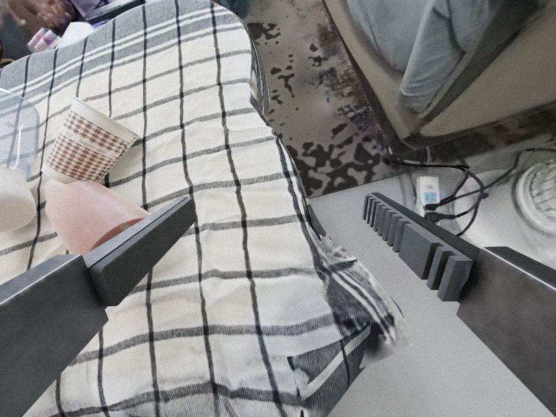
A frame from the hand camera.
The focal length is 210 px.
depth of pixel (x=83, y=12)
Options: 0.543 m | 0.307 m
0.543 m
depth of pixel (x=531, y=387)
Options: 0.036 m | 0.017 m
0.036 m
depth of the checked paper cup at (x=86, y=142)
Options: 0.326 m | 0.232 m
0.232 m
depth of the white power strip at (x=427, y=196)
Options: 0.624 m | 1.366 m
0.624 m
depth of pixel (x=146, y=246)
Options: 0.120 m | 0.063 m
0.063 m
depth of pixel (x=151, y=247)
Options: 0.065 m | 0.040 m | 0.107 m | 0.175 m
0.065 m
